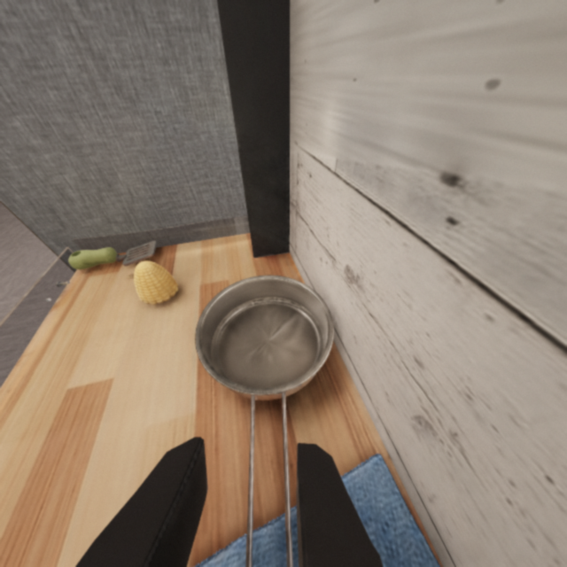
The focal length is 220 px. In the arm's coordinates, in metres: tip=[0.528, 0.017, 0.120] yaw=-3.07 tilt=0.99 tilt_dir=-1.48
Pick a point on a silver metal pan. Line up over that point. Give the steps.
Silver metal pan: at (265, 342)
Where the gripper would land: (265, 479)
Gap right in the picture ≈ -0.005 m
Gap up in the picture ≈ 0.084 m
Picture right, in the arm's axes = (cos(yaw), sin(yaw)) = (cos(-3.07), sin(-3.07)) = (-0.997, -0.072)
Picture up, in the arm's axes = (-sin(yaw), cos(yaw)) = (0.072, -0.997)
Move = gap right × picture right + gap up × picture up = -0.005 × (-0.997, -0.072) + 0.084 × (0.072, -0.997) = (0.011, -0.083) m
New position = tip + move = (0.528, 0.017) + (0.011, -0.083) = (0.539, -0.066) m
Distance to move = √(0.011² + (-0.083)²) = 0.084 m
Lined up to begin with (within 0.02 m)? 0.084 ≥ 0.02, so no
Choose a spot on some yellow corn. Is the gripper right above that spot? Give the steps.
Yellow corn: at (151, 273)
Where the gripper would land: (265, 479)
Gap right in the picture ≈ -0.110 m
Gap up in the picture ≈ 0.137 m
Picture right, in the arm's axes = (cos(yaw), sin(yaw)) = (cos(-3.07), sin(-3.07)) = (-0.997, -0.072)
Picture up, in the arm's axes = (-sin(yaw), cos(yaw)) = (0.072, -0.997)
Move = gap right × picture right + gap up × picture up = -0.110 × (-0.997, -0.072) + 0.137 × (0.072, -0.997) = (0.120, -0.129) m
New position = tip + move = (0.528, 0.017) + (0.120, -0.129) = (0.648, -0.112) m
Distance to move = √(0.120² + (-0.129)²) = 0.176 m
Lined up (within 0.02 m)? 0.176 ≥ 0.02, so no
